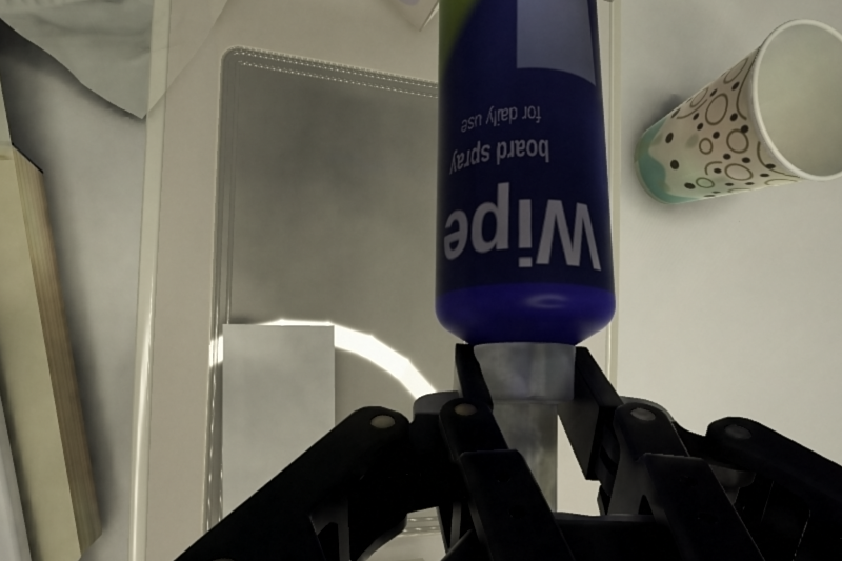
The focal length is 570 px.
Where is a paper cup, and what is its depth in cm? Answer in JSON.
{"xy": [814, 95], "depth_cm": 34.4}
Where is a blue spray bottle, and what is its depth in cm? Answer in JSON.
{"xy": [509, 121], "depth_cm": 14.9}
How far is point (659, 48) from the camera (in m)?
0.416
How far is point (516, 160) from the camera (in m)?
0.147
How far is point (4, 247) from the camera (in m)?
0.251
